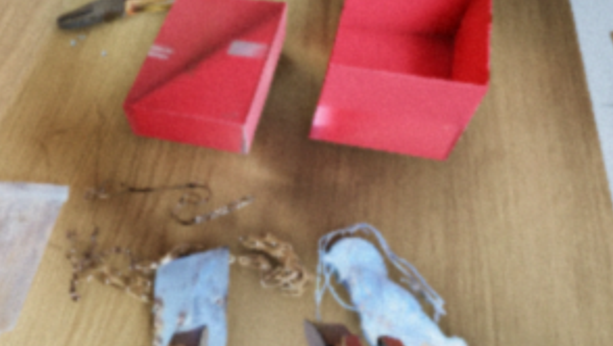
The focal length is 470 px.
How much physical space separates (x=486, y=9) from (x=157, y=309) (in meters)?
0.283

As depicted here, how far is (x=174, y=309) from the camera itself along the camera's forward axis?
0.273 metres

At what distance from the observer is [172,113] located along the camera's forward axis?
322 millimetres

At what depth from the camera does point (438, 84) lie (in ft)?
0.946

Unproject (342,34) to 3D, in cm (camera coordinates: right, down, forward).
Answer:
(2.4, -11.9, 41.3)

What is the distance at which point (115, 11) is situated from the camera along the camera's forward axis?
416 millimetres

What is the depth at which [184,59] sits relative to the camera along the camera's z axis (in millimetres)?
350

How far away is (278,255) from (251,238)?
0.021 m

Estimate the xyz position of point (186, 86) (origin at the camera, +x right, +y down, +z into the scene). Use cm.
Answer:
(-9.4, -6.4, 33.5)

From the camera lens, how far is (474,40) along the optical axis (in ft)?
1.119

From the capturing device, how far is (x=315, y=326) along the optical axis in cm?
20.4

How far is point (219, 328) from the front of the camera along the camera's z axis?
0.262 meters
